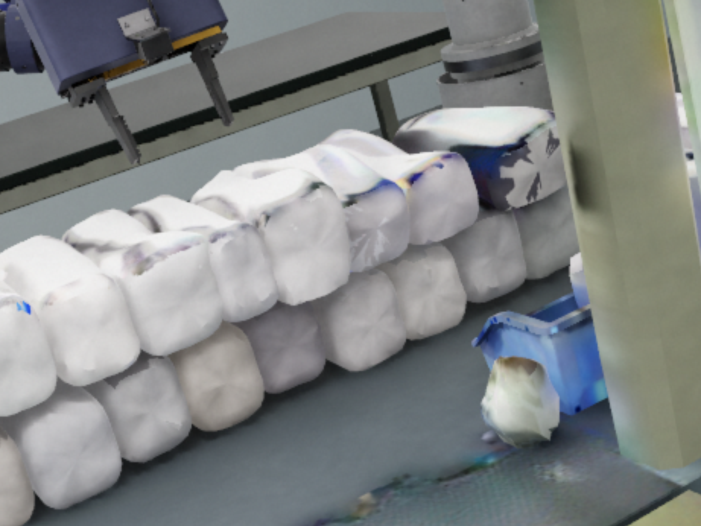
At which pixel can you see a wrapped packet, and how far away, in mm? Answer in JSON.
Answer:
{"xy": [152, 280], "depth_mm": 927}

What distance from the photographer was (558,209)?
3.605 feet

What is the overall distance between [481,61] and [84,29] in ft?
2.112

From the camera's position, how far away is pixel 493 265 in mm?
1069

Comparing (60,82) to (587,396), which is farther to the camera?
(60,82)

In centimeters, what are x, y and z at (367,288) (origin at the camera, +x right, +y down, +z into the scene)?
(1.3, 1.9, 101.7)

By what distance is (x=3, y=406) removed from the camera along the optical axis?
893 mm

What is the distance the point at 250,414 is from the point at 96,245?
0.580 ft

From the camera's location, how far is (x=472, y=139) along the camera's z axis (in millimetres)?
1101

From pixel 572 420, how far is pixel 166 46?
444 millimetres

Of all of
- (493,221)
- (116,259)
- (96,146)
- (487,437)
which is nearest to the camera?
(487,437)

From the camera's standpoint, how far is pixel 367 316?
1014 mm

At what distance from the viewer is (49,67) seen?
1.076 metres

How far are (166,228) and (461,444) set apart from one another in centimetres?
30.8

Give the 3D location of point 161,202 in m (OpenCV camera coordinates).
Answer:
(-0.156, -0.050, 1.108)

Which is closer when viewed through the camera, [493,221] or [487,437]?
[487,437]

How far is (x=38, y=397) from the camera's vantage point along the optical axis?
0.900 m

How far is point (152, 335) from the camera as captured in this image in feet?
3.069
